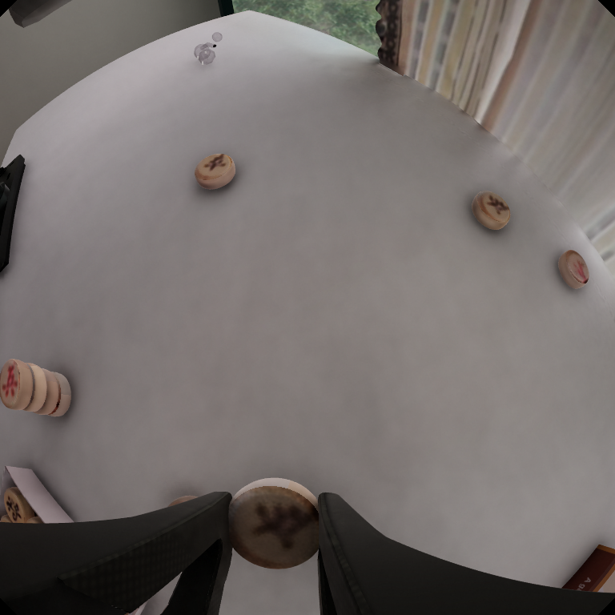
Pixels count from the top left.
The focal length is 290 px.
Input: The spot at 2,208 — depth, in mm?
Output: 167 millimeters
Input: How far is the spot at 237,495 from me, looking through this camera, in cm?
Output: 6.2 centimeters
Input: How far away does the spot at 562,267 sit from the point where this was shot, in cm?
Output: 13.9 centimeters
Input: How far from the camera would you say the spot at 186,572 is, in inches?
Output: 1.7 inches
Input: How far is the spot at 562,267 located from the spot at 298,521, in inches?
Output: 8.0 inches
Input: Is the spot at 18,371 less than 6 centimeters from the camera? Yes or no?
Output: no
